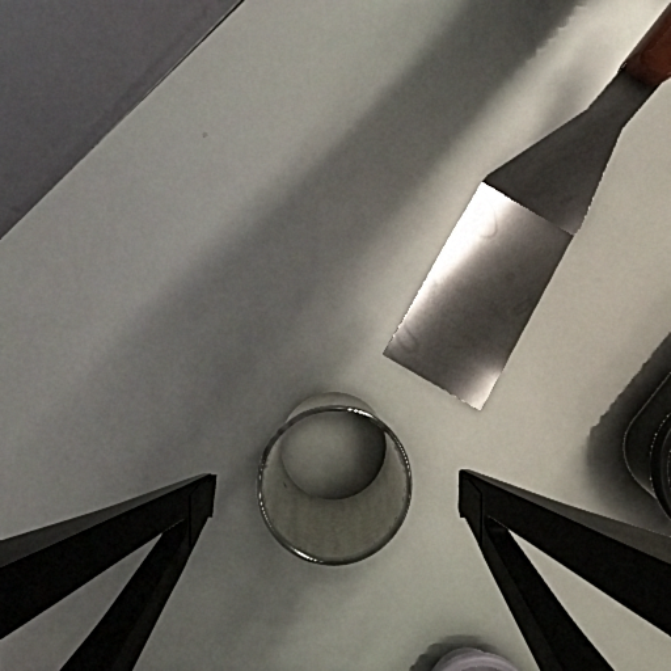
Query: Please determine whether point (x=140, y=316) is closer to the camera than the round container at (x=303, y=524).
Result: No
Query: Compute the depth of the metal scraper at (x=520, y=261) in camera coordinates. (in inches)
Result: 5.3
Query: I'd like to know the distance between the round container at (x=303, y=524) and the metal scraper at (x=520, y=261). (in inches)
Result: 7.8
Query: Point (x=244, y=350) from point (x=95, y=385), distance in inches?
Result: 3.6
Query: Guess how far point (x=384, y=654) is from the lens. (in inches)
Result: 4.9
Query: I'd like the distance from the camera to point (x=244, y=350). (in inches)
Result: 5.1
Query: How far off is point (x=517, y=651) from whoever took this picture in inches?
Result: 5.0
